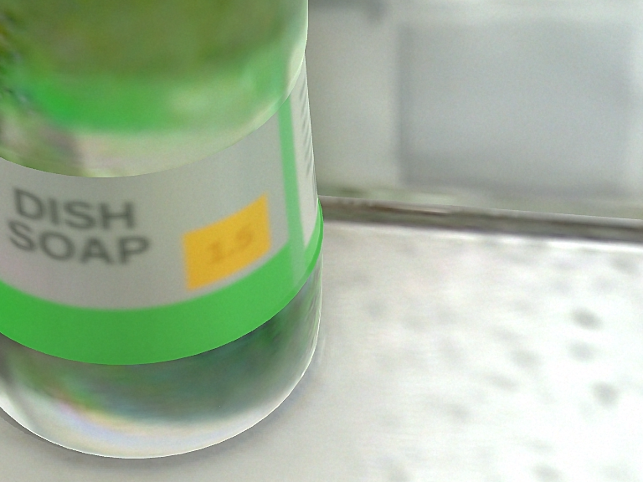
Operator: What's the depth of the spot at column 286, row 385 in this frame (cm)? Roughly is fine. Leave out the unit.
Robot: 94
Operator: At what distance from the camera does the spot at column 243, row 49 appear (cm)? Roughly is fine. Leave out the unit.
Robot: 84
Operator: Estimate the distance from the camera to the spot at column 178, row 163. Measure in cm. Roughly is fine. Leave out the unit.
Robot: 85
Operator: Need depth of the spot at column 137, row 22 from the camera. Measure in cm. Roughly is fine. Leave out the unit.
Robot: 82
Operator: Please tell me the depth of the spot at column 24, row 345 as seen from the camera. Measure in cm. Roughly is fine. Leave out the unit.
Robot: 91
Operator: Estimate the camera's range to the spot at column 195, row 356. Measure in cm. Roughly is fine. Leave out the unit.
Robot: 90
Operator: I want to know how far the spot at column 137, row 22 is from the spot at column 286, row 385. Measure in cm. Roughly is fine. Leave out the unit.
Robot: 16
